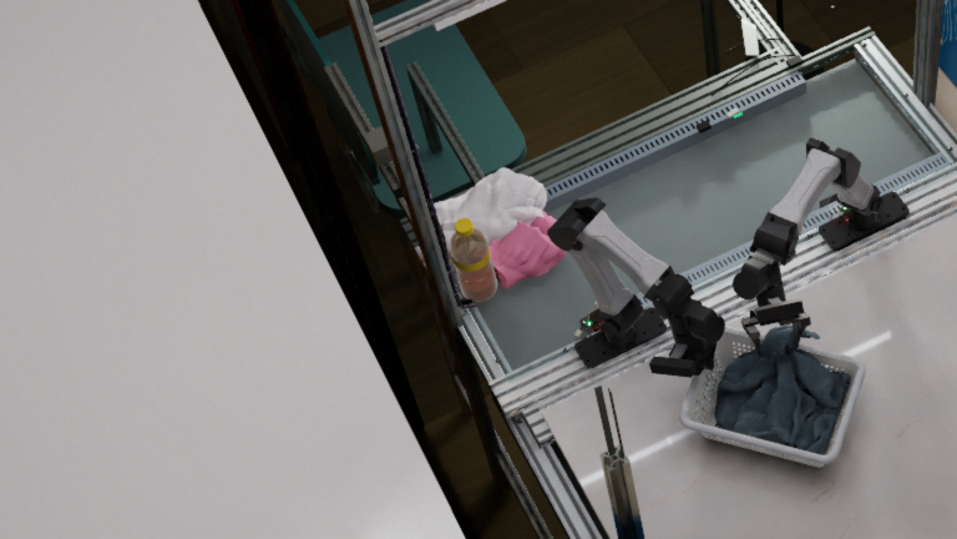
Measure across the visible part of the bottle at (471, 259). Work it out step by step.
Actual span ≈ 8.5 cm
Opposite edges: (453, 264), (490, 255)
Span in the image = sqrt((490 - 453)^2 + (264 - 255)^2) = 38 px
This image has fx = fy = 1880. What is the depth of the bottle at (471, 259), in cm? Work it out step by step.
Depth = focal length * actual span / span in the image = 1880 * 8.5 / 38 = 420.5 cm
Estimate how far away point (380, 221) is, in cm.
544.1
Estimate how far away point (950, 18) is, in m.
4.100
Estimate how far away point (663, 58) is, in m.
5.626
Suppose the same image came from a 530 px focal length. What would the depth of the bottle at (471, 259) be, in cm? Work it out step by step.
Depth = focal length * actual span / span in the image = 530 * 8.5 / 38 = 118.6 cm
